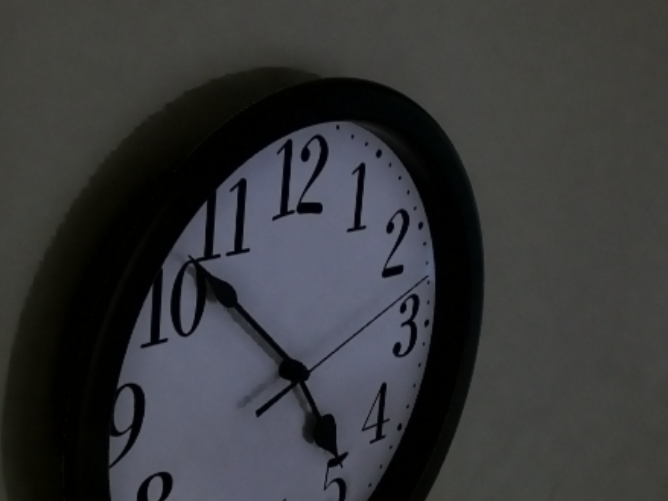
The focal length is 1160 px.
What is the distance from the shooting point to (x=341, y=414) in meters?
0.532

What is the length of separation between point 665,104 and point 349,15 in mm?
343

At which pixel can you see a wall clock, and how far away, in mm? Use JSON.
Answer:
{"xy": [225, 401], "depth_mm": 468}

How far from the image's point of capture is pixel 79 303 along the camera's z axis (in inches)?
16.65

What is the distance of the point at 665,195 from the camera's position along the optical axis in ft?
2.640

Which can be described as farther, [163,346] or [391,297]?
[391,297]

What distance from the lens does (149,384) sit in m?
0.433

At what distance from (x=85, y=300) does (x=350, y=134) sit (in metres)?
0.138

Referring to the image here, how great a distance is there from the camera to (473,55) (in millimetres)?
585

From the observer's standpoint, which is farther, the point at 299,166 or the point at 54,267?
the point at 299,166

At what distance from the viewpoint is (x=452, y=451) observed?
0.658 metres

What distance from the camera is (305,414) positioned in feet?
1.675

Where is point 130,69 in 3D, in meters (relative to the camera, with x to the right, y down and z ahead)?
(-0.074, -0.066, 0.418)

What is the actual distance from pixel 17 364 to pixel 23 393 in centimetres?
1.2

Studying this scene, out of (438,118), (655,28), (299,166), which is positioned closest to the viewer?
(299,166)

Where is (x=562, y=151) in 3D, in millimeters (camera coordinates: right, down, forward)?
(134, -58, 678)

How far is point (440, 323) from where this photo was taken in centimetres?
57.0

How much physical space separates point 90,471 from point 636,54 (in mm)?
470
